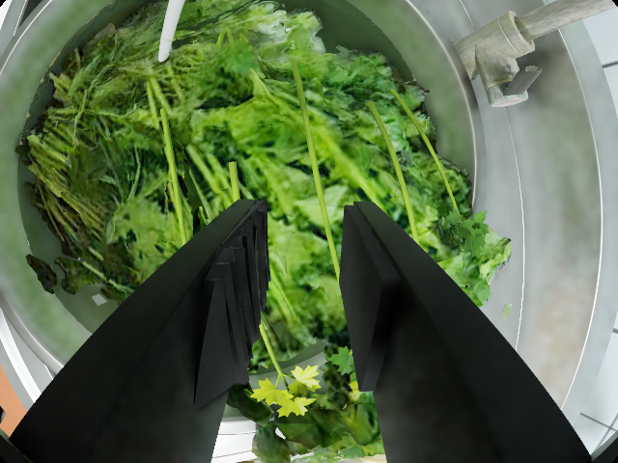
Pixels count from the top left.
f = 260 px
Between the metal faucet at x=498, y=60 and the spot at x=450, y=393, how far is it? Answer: roughly 26.3 cm
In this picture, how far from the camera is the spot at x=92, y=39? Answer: roughly 13.7 cm
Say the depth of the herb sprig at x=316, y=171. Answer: roughly 14.3 cm
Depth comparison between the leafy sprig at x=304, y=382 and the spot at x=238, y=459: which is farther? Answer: the spot at x=238, y=459
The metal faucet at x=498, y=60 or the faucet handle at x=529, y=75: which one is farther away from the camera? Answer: the metal faucet
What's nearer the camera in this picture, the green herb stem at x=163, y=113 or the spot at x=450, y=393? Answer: the spot at x=450, y=393
